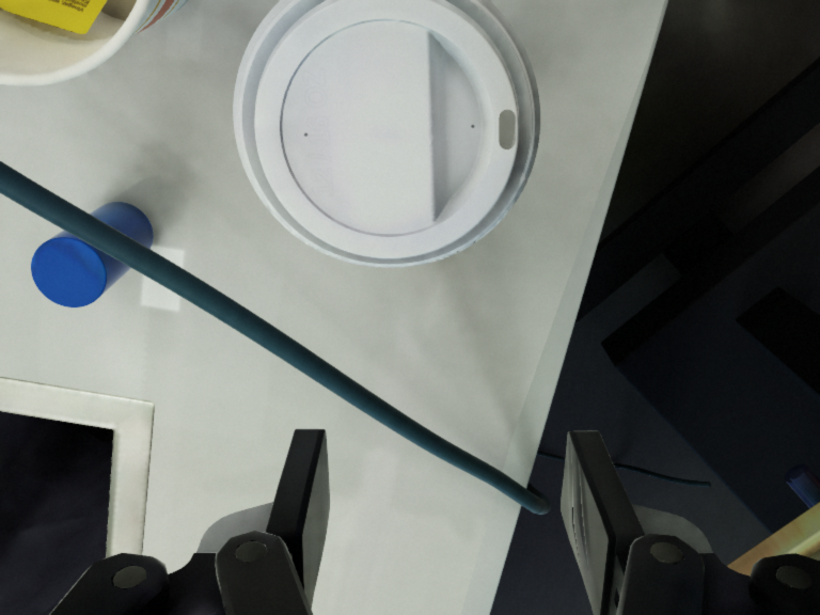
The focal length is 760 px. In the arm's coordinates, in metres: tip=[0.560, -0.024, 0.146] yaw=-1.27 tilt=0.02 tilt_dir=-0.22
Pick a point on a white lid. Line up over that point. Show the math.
White lid: at (422, 104)
Spot straight below the gripper: (421, 231)
Gap right in the image ~ -0.003 m
Gap up in the image ~ 0.071 m
Image right, in the arm's axes = (cos(yaw), sin(yaw)) = (cos(-1.27), sin(-1.27)) = (0.296, -0.955)
Image up, in the arm's axes = (-sin(yaw), cos(yaw)) = (0.955, 0.296)
Move = gap right * image right + gap up * image up = -0.003 * (0.296, -0.955) + 0.071 * (0.955, 0.296) = (0.067, 0.024) m
New position = tip + move = (0.560, -0.024) + (0.067, 0.024) = (0.627, 0.000) m
Length of the move = sqrt(0.067**2 + 0.024**2) = 0.071 m
Lined up to begin with (within 0.02 m)? 0.071 >= 0.02, so no
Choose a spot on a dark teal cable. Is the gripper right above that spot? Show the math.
Dark teal cable: at (88, 229)
Spot straight below the gripper: (421, 231)
Gap right in the image ~ -0.109 m
Gap up in the image ~ 0.032 m
Image right, in the arm's axes = (cos(yaw), sin(yaw)) = (cos(-1.27), sin(-1.27)) = (0.296, -0.955)
Image up, in the arm's axes = (-sin(yaw), cos(yaw)) = (0.955, 0.296)
Move = gap right * image right + gap up * image up = -0.109 * (0.296, -0.955) + 0.032 * (0.955, 0.296) = (-0.002, 0.114) m
New position = tip + move = (0.560, -0.024) + (-0.002, 0.114) = (0.558, 0.090) m
Length of the move = sqrt((-0.002)**2 + 0.114**2) = 0.114 m
Lined up (within 0.02 m)? 0.114 >= 0.02, so no
